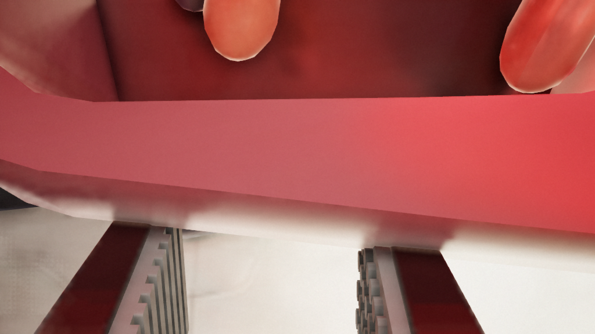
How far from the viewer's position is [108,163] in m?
0.08

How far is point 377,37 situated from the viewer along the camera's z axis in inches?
5.39

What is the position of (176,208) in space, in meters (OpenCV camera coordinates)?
(-0.014, 0.005, 0.083)

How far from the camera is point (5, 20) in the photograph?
9.3cm

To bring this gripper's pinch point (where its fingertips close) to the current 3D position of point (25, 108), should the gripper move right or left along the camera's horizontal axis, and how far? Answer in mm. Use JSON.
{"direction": "left", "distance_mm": 27}

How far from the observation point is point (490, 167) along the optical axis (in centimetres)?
7.9

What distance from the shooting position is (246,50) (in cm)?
11.1

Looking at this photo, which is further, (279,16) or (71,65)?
(279,16)

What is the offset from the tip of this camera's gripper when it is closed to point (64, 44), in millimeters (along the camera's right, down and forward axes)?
(-33, -36, 7)

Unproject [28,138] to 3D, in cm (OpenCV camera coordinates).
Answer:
(-3.1, -0.3, 8.1)

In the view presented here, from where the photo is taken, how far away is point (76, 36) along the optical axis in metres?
0.12

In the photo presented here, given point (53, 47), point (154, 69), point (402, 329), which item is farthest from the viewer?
point (154, 69)

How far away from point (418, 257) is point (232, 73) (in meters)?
0.06

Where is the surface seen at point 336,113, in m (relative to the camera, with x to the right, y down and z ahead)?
(0.004, -0.006, 0.081)

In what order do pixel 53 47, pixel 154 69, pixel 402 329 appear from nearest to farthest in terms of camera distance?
1. pixel 402 329
2. pixel 53 47
3. pixel 154 69

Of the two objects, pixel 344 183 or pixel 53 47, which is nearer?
pixel 344 183

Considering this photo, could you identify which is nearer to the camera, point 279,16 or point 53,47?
point 53,47

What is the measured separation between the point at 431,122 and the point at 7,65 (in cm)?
5.2

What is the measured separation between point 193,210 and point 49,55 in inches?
1.56

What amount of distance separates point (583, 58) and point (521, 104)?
1.93 inches

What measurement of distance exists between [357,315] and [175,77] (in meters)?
0.06

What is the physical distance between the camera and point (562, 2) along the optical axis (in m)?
0.11

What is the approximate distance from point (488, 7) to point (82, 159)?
89 mm

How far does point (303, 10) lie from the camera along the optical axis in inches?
5.44

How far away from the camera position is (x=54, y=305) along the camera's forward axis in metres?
0.08

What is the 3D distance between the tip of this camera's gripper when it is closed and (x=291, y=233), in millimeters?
18

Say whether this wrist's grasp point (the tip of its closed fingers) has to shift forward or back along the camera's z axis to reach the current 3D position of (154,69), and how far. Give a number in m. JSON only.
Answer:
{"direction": "forward", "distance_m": 0.030}
